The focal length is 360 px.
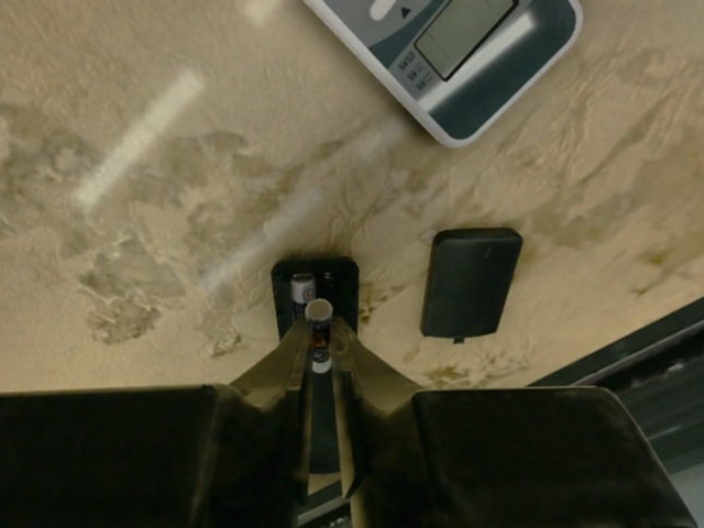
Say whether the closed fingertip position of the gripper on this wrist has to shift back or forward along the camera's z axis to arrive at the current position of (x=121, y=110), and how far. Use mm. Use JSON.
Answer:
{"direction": "back", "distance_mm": 21}

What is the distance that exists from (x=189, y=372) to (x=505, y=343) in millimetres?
170

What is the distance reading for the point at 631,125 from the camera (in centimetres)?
14.3

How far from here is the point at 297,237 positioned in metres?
0.15

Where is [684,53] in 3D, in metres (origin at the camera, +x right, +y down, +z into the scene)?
(0.114, -0.072, 0.131)

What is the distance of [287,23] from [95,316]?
0.15 m

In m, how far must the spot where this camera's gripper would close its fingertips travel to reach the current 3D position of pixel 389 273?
0.04

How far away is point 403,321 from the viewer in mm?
184

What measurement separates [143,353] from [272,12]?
0.16 m

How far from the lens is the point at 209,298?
0.17 m

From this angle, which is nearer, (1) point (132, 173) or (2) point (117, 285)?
(1) point (132, 173)

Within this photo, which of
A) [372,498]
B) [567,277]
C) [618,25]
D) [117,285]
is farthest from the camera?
[567,277]

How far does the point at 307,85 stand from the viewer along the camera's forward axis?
124 mm

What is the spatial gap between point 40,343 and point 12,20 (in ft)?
0.46

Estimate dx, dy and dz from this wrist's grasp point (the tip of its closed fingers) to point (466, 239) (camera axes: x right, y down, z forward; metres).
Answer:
(0.060, -0.030, 0.011)

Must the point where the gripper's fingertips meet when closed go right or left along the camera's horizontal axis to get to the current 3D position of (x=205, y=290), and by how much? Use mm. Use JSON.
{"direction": "left", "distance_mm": 55}

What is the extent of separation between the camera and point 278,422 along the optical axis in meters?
0.07

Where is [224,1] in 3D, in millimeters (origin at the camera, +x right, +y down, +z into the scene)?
(-39, -80, 109)

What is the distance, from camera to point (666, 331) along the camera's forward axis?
0.22 meters

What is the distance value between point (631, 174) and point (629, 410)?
0.16 metres

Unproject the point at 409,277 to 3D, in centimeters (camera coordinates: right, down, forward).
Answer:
(2.6, 0.7, 17.0)

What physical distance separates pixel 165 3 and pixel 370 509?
5.72 inches

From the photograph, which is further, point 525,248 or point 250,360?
point 250,360

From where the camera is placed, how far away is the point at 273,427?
61mm

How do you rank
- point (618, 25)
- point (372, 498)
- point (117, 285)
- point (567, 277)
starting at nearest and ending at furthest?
point (372, 498) → point (618, 25) → point (117, 285) → point (567, 277)

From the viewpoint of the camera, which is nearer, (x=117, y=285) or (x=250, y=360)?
(x=117, y=285)

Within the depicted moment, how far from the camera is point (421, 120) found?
11.8 centimetres
